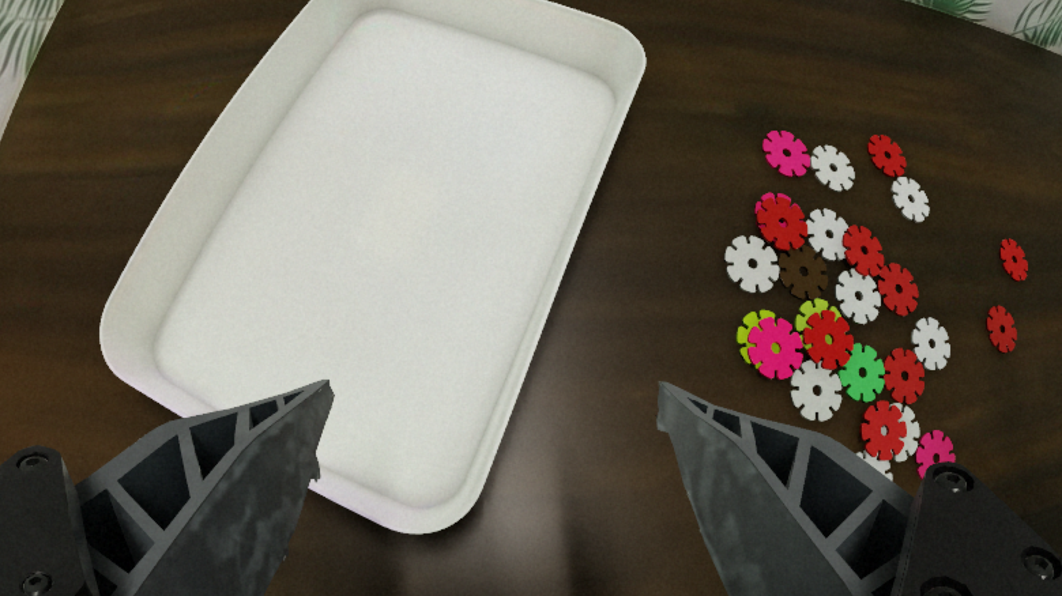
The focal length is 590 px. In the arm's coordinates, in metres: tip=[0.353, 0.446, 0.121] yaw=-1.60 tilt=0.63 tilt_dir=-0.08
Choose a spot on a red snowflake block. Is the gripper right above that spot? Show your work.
Red snowflake block: pixel (887, 417)
Going straight down, the gripper lands at: (482, 452)
Offset right in the picture: about 0.211 m
Offset up in the picture: about 0.009 m
Picture right, in the arm's axes = (cos(yaw), sin(yaw)) = (cos(-1.60), sin(-1.60)) = (-0.029, -1.000)
Picture up, in the arm's axes = (-sin(yaw), cos(yaw)) = (1.000, -0.029)
Move = offset right * picture right + offset up * picture up = 0.211 * (-0.029, -1.000) + 0.009 * (1.000, -0.029) = (0.003, -0.211) m
New position = tip + move = (0.353, 0.446) + (0.003, -0.211) = (0.356, 0.235) m
Length of the move = sqrt(0.003^2 + (-0.211)^2) = 0.211 m
Lined up (within 0.02 m)? 0.211 >= 0.02, so no
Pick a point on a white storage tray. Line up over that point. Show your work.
White storage tray: pixel (409, 282)
Going straight down, the gripper lands at: (482, 452)
Offset right in the picture: about -0.035 m
Offset up in the picture: about 0.079 m
Picture right, in the arm's axes = (cos(yaw), sin(yaw)) = (cos(-1.60), sin(-1.60)) = (-0.029, -1.000)
Picture up, in the arm's axes = (-sin(yaw), cos(yaw)) = (1.000, -0.029)
Move = offset right * picture right + offset up * picture up = -0.035 * (-0.029, -1.000) + 0.079 * (1.000, -0.029) = (0.080, 0.033) m
New position = tip + move = (0.353, 0.446) + (0.080, 0.033) = (0.433, 0.479) m
Length of the move = sqrt(0.080^2 + 0.033^2) = 0.087 m
Lined up before moving (within 0.02 m)? 0.087 >= 0.02, so no
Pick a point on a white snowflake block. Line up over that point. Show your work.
White snowflake block: pixel (810, 403)
Going straight down, the gripper lands at: (482, 452)
Offset right in the picture: about 0.163 m
Offset up in the picture: about 0.021 m
Picture right, in the arm's axes = (cos(yaw), sin(yaw)) = (cos(-1.60), sin(-1.60)) = (-0.029, -1.000)
Picture up, in the arm's axes = (-sin(yaw), cos(yaw)) = (1.000, -0.029)
Move = offset right * picture right + offset up * picture up = 0.163 * (-0.029, -1.000) + 0.021 * (1.000, -0.029) = (0.016, -0.164) m
New position = tip + move = (0.353, 0.446) + (0.016, -0.164) = (0.369, 0.282) m
Length of the move = sqrt(0.016^2 + (-0.164)^2) = 0.165 m
Lined up before moving (within 0.02 m)? 0.165 >= 0.02, so no
